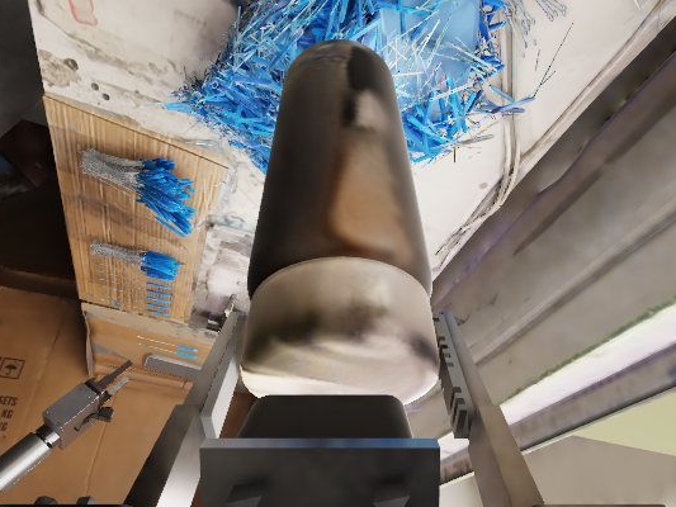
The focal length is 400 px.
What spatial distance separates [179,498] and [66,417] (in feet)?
2.610

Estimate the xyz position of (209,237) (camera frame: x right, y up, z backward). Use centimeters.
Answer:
(-20.4, 2.6, -65.0)

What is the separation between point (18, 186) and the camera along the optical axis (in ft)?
3.734

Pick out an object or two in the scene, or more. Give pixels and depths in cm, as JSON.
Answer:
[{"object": "dark cylindrical container", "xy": [350, 103], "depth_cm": 18.9}]

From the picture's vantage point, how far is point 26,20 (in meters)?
0.615

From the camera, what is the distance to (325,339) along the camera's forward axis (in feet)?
0.376

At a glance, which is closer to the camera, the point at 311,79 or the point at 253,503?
the point at 253,503

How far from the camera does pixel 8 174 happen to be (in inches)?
46.67

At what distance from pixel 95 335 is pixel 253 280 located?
0.938 meters

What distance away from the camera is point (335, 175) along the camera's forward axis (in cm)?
15.3

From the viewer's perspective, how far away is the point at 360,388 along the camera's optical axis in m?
0.140

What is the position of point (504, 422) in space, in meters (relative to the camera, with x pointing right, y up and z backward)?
(0.042, -0.043, -0.100)

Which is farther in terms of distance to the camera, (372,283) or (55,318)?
(55,318)

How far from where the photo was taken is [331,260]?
0.129m

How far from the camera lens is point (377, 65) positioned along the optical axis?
0.232 meters

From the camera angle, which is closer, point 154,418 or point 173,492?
point 173,492

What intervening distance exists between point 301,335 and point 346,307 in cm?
1.5

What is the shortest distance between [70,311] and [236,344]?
3.760ft
